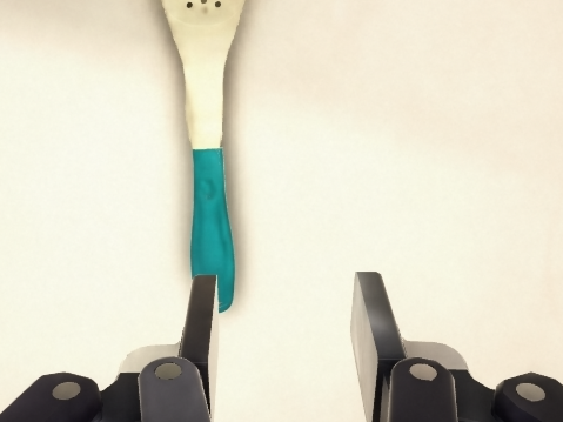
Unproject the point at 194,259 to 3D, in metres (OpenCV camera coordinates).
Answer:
(-0.035, 0.019, 0.274)

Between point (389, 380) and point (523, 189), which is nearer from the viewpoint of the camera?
point (389, 380)

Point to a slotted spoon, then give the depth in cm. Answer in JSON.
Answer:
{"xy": [207, 29], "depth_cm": 26.0}

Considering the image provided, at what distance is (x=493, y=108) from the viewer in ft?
0.898

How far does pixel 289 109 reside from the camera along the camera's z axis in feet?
0.894

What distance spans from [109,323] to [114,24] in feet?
0.401

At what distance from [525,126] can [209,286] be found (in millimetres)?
167

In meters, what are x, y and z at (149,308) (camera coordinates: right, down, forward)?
(-0.056, 0.041, 0.287)

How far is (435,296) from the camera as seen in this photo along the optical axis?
28.8cm

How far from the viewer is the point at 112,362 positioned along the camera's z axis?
29.1 centimetres

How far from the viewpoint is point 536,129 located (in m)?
0.276

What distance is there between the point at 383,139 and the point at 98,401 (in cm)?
18.1

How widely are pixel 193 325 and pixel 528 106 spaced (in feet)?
0.601

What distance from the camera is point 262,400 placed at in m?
0.295

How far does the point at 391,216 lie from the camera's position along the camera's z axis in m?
0.281

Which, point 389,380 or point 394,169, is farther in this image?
point 394,169

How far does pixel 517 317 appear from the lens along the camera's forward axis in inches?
11.43
